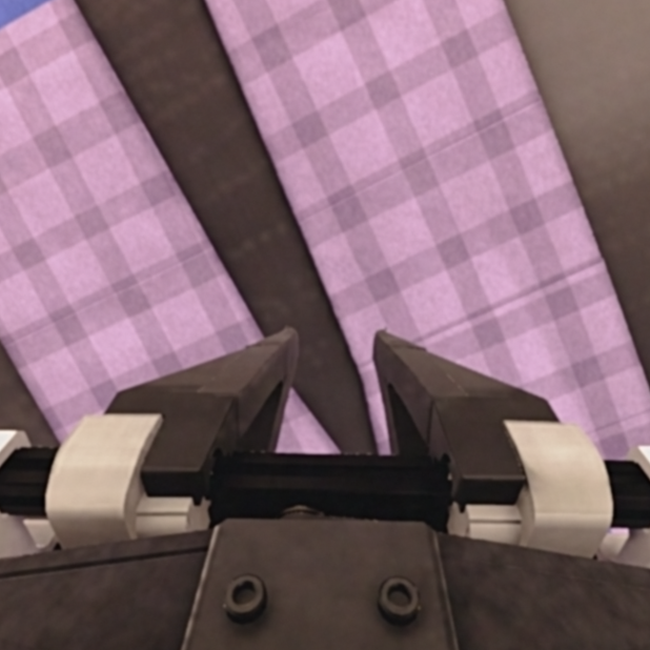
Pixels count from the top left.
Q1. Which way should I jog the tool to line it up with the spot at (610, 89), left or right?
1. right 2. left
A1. 1

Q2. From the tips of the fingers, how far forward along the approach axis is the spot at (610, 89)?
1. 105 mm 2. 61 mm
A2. 1

